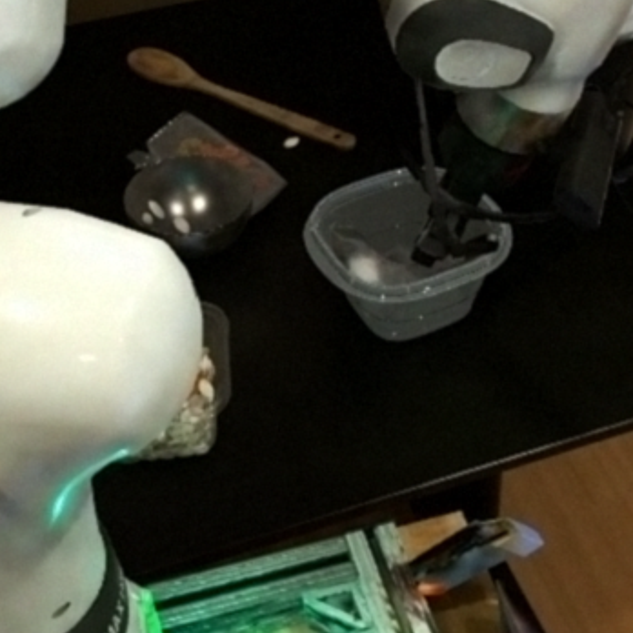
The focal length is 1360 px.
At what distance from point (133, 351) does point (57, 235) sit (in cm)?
6.0

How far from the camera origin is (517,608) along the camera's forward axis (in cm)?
89.0

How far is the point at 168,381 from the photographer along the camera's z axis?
0.570 metres

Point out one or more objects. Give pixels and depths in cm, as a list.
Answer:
- metal bowl (213, 180): 133.4 cm
- wooden spoon (162, 66): 153.3 cm

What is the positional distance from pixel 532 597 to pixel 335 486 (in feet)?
2.830

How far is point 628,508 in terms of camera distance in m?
1.971

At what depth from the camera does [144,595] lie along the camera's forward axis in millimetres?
798

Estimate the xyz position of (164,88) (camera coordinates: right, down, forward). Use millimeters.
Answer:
(-168, -253, 1514)

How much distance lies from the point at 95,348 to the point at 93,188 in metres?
0.865

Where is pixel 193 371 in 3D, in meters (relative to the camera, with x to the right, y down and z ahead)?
(-0.053, 0.024, 0.590)

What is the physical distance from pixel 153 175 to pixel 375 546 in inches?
20.18

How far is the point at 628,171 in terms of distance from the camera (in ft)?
3.666

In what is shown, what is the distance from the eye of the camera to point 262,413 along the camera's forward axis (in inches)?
45.49

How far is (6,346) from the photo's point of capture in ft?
1.797

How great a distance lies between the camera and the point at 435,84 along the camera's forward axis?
3.138 ft
